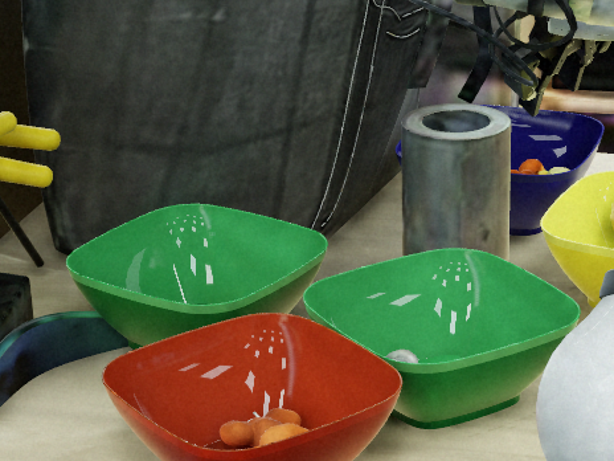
From the camera's point of view, is pixel (371,400) more than 6 ft away? True or false?
false
I want to know how far pixel (465,180) is from the camera. (in feet) Number only.
5.7
Looking at this photo, what's the depth of pixel (127,192)? (in feet) Number only.
6.0
